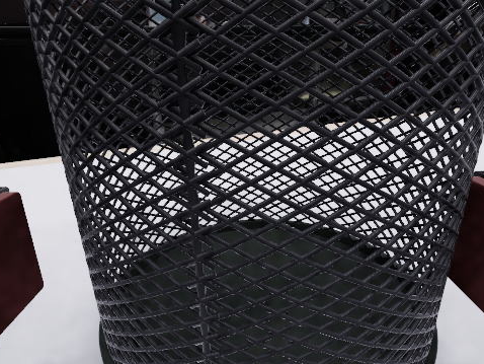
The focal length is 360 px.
gripper to the surface at [65, 291]: go left or go right?
left
Looking at the image, how far left or right of the fingertips is the surface at [59, 221]? In centimetres, please.
left by 7.8
What's the along-axis gap between the gripper tips and the surface at [59, 221]? In centimetres, please. Number only.
7.1
How far above or below the gripper's pointing line is the surface at [65, 291] in the wrist camera image? In centimetres, please.
down by 3.0
